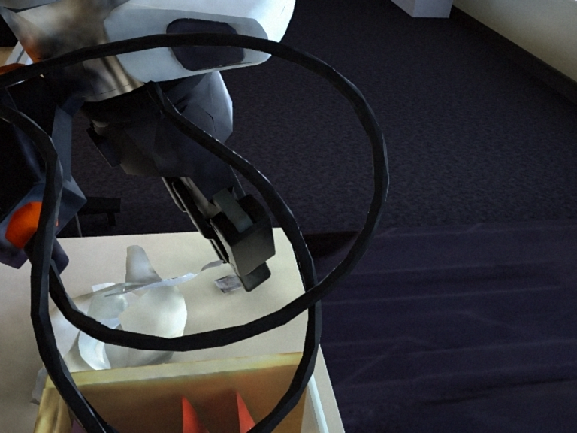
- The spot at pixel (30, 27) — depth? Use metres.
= 0.233
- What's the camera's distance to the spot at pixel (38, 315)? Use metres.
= 0.177
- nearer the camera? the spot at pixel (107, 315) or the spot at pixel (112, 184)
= spot at pixel (107, 315)
